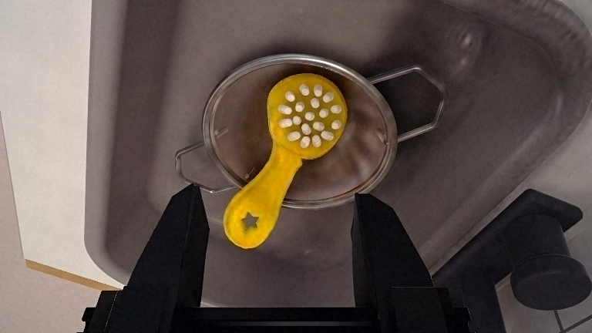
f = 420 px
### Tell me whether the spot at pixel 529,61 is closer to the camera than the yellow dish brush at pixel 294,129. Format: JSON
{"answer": true}

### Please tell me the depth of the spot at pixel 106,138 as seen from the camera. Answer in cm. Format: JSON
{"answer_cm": 19.0}

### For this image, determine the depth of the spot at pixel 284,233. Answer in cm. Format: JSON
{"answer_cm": 31.1}

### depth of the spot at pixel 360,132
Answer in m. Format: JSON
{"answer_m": 0.233}

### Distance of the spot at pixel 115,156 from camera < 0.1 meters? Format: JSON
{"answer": false}

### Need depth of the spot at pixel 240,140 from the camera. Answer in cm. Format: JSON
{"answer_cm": 24.2}

